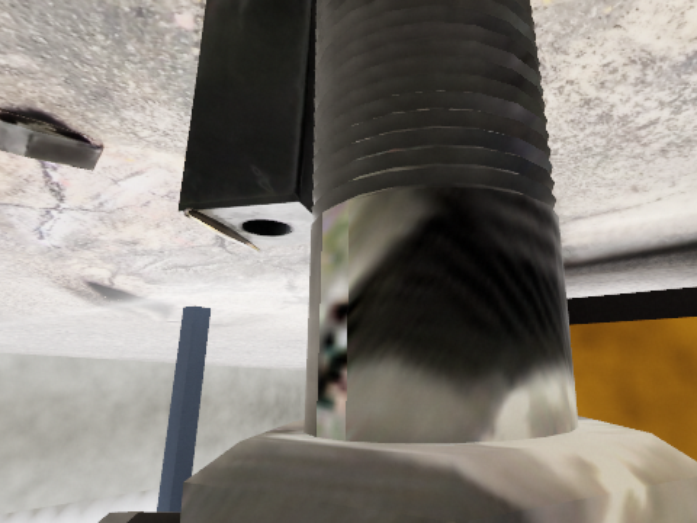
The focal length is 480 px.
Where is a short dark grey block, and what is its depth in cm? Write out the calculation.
Position in the image: (70, 146)
Opposite edges: (39, 159), (51, 123)
Apparent size = sqrt((51 - 39)^2 + (159 - 123)^2) = 38 px
Physical size: about 7.0 cm
Distance from the camera = focal length * physical size / apparent size = 480 * 7.0 / 38 = 88.4 cm
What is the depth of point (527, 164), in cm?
7.8
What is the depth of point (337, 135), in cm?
8.0
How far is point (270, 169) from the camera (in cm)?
51.2
